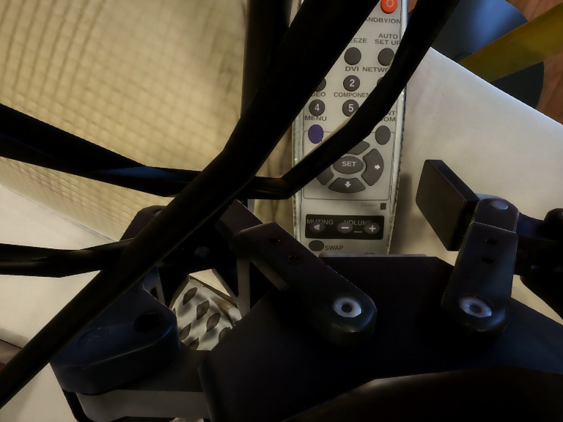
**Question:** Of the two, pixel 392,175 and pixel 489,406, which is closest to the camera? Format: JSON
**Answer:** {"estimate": "pixel 489,406"}

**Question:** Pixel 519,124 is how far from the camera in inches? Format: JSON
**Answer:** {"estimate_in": 8}

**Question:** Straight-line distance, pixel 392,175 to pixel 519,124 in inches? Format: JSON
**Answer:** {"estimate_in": 4}

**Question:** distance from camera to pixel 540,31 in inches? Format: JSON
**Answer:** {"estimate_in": 20}

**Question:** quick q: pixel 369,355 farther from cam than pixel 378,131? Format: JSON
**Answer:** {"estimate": false}

